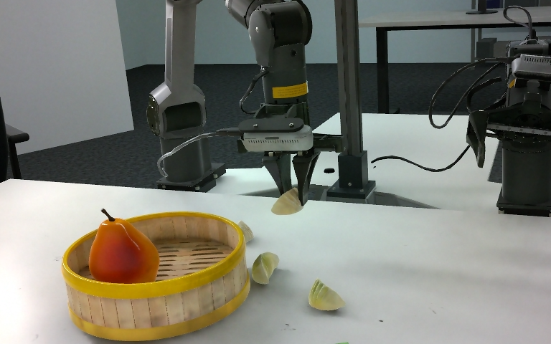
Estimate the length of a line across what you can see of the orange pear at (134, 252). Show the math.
Physical size ≈ 7.7 cm
Endpoints: (93, 242), (159, 259)
Size in the image = √((159 − 93)² + (259 − 242)²) = 68 px
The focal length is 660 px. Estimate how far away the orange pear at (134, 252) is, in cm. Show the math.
Distance = focal length × physical size ÷ size in the image = 660 × 7.7 ÷ 68 = 74.7 cm
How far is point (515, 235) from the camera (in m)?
0.899
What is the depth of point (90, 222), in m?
1.069
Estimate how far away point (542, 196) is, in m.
0.969
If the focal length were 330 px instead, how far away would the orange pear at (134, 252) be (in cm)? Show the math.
Distance = focal length × physical size ÷ size in the image = 330 × 7.7 ÷ 68 = 37.4 cm
